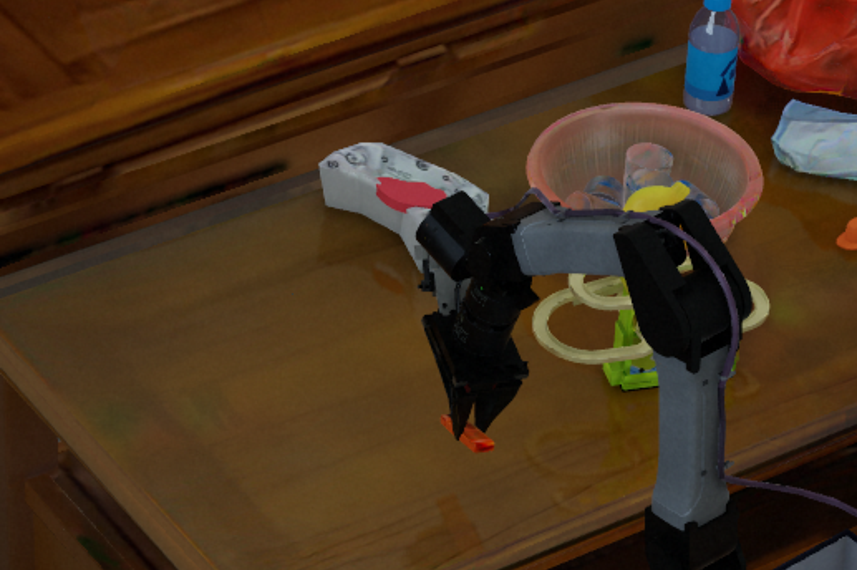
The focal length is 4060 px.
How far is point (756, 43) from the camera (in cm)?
466.8
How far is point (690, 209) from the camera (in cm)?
379.2
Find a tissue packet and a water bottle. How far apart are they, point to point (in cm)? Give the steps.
Tissue packet: at (804, 128), depth ≈ 465.3 cm
Water bottle: at (718, 70), depth ≈ 467.5 cm
Difference across the image ≈ 11.9 cm
Depth difference = 467.5 − 465.3 = 2.2 cm
Total distance = √(difference across the image² + depth difference²) = √(11.9² + 2.2²) = 12.1 cm
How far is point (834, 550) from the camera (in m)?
4.31
